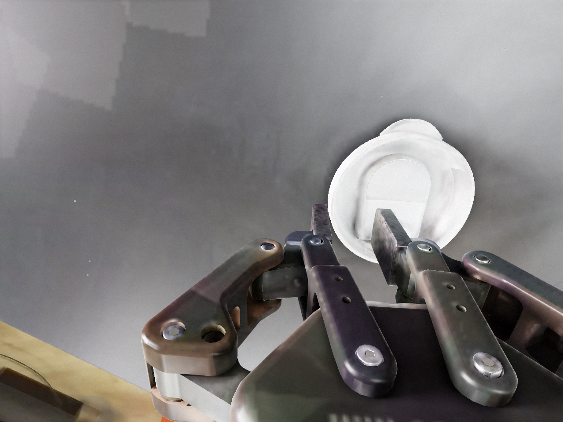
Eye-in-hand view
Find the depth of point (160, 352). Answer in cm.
roughly 7.7 cm
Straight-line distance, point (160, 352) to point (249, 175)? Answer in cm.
roughly 15.3 cm
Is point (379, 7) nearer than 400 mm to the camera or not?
yes
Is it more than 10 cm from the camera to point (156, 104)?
yes
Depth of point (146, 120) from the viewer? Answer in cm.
roughly 20.7 cm
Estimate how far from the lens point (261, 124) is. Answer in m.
roughly 0.205 m
